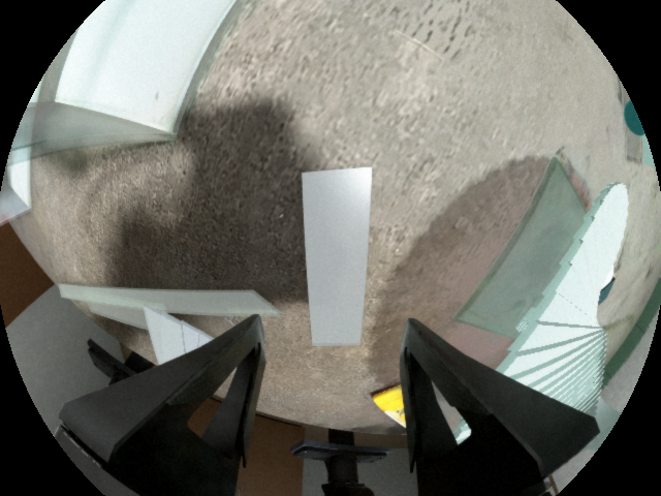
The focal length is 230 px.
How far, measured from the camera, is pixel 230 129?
0.126 m

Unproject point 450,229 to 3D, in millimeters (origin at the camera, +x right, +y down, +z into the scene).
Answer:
(90, -13, 156)

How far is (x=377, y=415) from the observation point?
26.8 cm

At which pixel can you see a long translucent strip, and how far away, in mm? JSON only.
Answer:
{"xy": [214, 306], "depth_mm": 171}

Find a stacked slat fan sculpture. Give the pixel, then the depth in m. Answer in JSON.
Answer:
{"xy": [545, 282], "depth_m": 0.174}

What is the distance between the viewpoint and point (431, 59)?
0.106 m

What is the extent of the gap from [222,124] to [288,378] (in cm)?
24.5

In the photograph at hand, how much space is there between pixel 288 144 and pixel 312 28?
8.3cm

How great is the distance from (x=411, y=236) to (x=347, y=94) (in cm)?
10.5

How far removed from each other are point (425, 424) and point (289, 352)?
16.5cm

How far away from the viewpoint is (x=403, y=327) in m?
0.193

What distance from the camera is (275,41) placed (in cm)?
10.2

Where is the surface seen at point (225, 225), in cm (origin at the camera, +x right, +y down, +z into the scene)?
(-7.5, -1.6, 15.2)

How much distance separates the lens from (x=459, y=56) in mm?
103

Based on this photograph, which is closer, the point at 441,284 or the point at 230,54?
the point at 230,54

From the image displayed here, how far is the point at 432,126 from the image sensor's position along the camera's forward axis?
12.6cm

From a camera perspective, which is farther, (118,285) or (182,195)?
(118,285)

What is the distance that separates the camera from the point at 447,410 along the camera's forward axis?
0.282 m

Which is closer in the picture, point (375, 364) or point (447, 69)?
point (447, 69)
